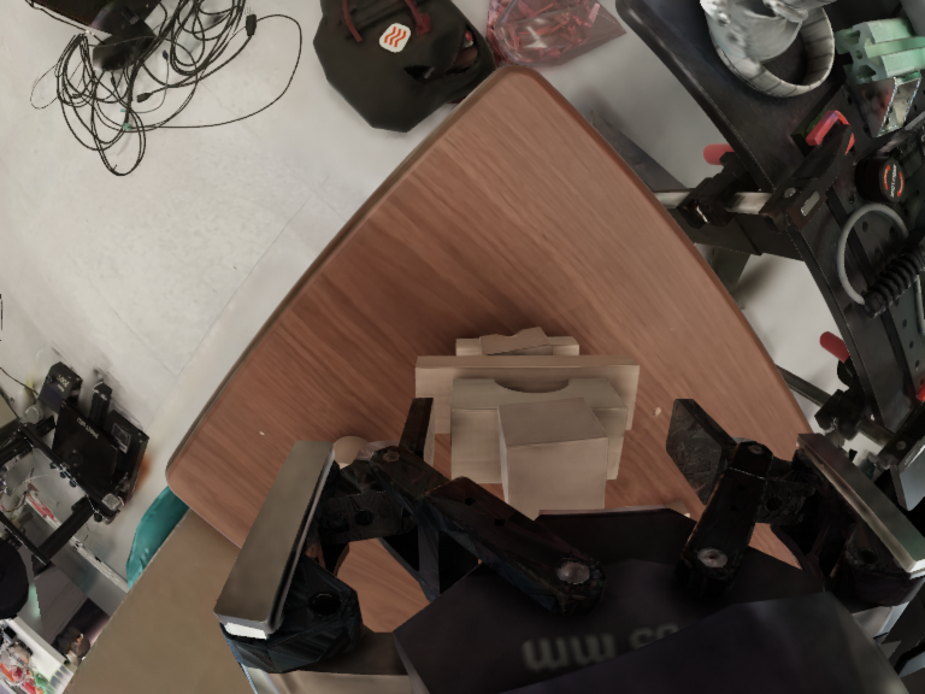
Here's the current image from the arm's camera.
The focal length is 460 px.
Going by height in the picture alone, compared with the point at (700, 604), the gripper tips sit higher.
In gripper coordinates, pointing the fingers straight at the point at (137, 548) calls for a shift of 10.3 inches left and 5.4 inches down.
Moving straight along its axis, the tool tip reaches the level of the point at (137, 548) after 1.3 inches.
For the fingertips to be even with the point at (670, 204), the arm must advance 9.6 inches.
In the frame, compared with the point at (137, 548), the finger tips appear higher.
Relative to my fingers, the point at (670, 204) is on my right.
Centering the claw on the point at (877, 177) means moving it 9.4 inches right and 4.6 inches up.
